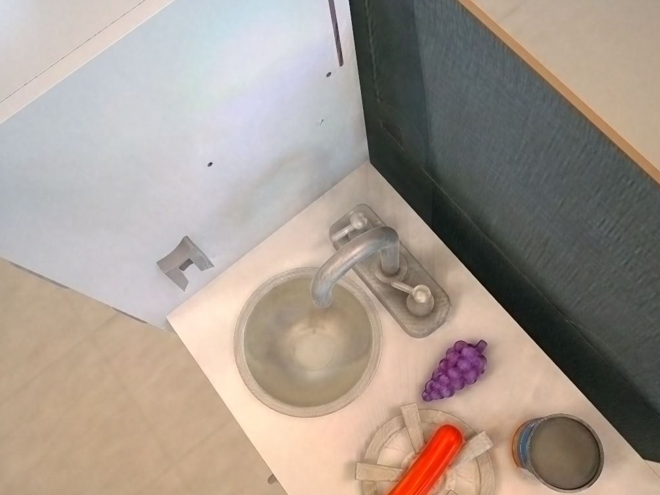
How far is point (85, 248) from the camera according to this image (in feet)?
1.557

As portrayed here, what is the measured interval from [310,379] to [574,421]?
0.287m

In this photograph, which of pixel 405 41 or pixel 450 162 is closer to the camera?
pixel 405 41

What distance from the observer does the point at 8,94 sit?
13.22 inches

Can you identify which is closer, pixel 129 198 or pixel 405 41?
pixel 129 198

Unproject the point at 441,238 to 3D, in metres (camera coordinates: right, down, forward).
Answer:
(0.174, -0.015, 0.944)

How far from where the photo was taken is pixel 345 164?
676mm

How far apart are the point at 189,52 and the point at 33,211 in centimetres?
14.9

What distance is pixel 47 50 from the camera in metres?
0.342

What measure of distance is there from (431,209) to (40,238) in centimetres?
56.9

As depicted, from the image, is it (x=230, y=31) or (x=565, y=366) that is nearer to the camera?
(x=230, y=31)

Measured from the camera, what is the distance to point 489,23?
0.390 m

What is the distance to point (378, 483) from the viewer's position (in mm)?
601

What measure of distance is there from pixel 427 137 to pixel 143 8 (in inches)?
14.79

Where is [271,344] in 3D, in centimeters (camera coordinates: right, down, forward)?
(-6.7, 11.2, 70.0)

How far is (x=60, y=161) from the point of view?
1.256ft

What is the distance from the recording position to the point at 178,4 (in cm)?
34.7

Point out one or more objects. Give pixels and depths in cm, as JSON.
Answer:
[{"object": "spout", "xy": [363, 250], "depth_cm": 50.9}, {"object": "purple grapes", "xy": [467, 361], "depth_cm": 59.3}, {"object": "tap handle", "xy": [423, 305], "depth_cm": 60.6}, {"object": "sink bowl", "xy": [324, 358], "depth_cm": 70.1}, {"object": "red hot dog", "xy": [450, 439], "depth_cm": 56.1}]
